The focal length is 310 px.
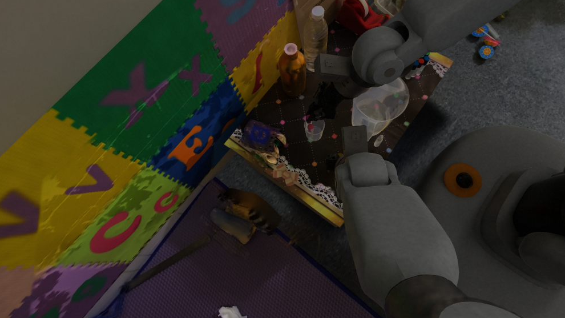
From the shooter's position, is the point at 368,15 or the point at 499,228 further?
the point at 368,15

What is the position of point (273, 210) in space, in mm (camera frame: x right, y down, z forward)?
(-33, 183, 1088)

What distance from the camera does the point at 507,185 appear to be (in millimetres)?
780

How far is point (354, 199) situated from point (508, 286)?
2.060 ft

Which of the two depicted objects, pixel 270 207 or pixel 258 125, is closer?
pixel 258 125

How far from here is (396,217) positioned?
13.92 inches

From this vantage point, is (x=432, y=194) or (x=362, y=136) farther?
(x=432, y=194)

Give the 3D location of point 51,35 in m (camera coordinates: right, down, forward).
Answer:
(-0.329, -0.176, 0.439)

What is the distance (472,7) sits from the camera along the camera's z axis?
452 mm

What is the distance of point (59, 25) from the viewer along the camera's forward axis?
439 millimetres

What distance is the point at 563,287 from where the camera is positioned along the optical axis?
73.9 centimetres

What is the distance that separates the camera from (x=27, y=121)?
48.5cm

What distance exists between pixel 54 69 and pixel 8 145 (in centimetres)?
14.3

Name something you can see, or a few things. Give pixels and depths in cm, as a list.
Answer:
- ruler [180,254]: 108.9 cm
- purple patterned ornament [255,140]: 88.6 cm
- gold bottle [297,65]: 80.8 cm

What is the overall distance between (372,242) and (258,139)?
1.985 ft

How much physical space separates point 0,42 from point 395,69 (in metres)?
0.57

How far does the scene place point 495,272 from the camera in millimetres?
762

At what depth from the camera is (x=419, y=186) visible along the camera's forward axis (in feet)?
2.99
